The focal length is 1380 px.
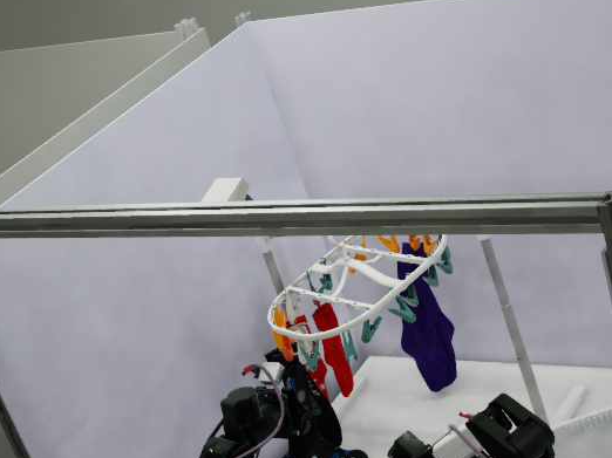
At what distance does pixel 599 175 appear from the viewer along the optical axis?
116.17 inches

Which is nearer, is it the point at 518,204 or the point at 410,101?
the point at 518,204

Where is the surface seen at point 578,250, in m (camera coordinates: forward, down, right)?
(3.075, 0.047, 0.604)

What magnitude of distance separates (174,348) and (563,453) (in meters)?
0.841

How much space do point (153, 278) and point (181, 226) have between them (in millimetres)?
818

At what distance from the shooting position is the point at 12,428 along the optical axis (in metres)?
2.594

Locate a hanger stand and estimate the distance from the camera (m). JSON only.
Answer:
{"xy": [530, 384], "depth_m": 2.929}

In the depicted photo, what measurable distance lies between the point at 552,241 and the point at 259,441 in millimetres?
872

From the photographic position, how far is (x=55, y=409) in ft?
8.736

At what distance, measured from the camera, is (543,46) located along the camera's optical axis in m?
2.858

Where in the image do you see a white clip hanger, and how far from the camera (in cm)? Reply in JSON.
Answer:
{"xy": [443, 248], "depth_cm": 292.0}

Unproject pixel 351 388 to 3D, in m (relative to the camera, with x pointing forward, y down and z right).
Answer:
(3.227, 0.372, 0.105)

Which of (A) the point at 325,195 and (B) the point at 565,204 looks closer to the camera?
(B) the point at 565,204

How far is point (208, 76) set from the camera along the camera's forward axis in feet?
10.094

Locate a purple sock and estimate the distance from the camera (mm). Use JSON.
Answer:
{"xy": [442, 328], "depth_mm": 3226}

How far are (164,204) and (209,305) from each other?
3.100 ft

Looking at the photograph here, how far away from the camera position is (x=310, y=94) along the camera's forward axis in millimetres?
3220

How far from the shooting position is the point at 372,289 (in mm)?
3443

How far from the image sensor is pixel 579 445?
2.798 m

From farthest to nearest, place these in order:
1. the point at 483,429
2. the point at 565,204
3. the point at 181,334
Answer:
the point at 181,334 > the point at 483,429 > the point at 565,204
